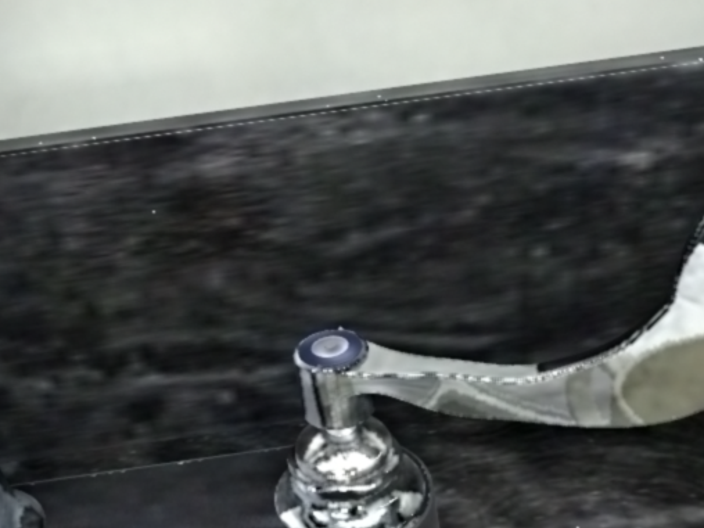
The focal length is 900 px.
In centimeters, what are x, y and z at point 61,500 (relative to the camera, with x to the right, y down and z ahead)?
(-7.8, 6.3, 23.3)

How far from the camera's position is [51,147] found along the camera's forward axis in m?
0.24

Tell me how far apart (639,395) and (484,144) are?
0.09 meters

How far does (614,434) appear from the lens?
270 millimetres

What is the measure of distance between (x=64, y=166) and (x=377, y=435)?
0.11 m

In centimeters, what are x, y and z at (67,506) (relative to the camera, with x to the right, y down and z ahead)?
(-7.6, 6.4, 23.1)

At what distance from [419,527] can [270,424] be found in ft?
0.29

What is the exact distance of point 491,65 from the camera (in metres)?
0.26

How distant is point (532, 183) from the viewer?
0.26 meters

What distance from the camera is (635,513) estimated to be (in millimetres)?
241

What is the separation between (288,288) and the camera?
26.7cm

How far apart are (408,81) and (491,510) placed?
0.12 m

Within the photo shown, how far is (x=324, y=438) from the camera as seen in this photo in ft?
0.70

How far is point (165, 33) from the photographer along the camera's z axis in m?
0.24

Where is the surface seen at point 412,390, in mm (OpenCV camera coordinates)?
(13, 28, 199)

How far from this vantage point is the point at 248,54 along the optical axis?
246 millimetres
